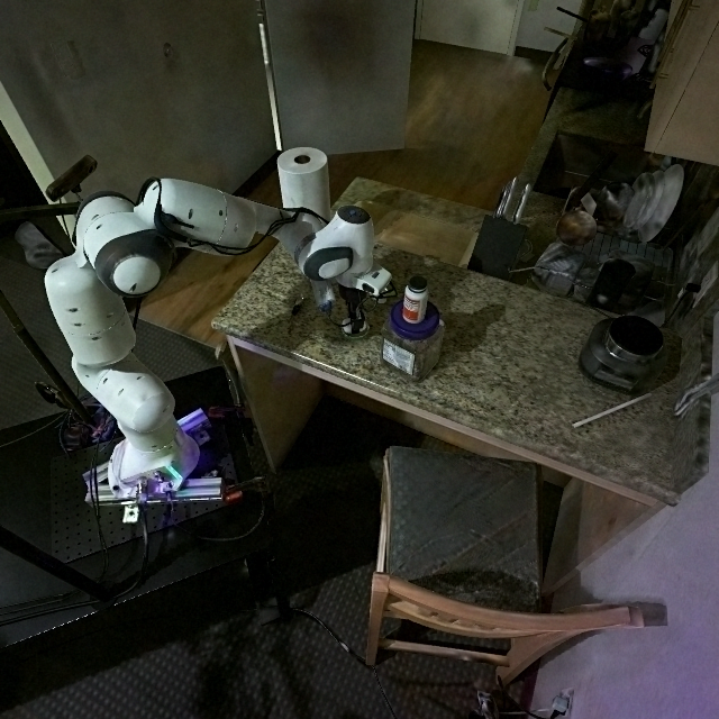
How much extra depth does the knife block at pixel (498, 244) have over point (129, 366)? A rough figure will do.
0.5 m.
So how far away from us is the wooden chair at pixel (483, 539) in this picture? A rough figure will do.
1.3 m.
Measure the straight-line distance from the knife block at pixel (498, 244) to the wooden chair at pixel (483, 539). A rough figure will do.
0.8 m.
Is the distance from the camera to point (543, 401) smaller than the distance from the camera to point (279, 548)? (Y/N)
Y.
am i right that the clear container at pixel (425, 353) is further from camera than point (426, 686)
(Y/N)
N.
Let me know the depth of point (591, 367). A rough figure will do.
1.2 m.
